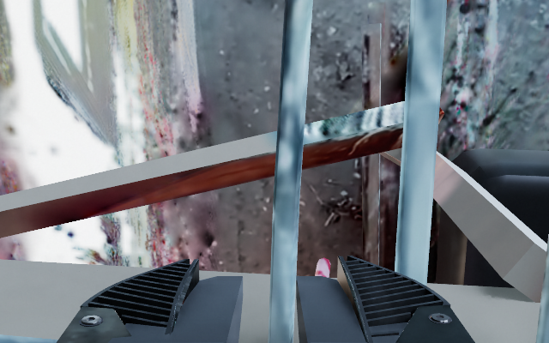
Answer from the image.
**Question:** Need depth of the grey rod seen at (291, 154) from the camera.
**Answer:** 20.2 cm.

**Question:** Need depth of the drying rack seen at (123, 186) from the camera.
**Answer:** 35.1 cm.

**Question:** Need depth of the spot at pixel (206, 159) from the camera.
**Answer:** 37.8 cm.

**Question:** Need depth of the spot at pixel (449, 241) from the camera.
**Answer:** 68.8 cm.

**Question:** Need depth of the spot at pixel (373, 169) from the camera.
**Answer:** 82.1 cm.

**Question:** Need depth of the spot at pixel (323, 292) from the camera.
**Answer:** 16.8 cm.

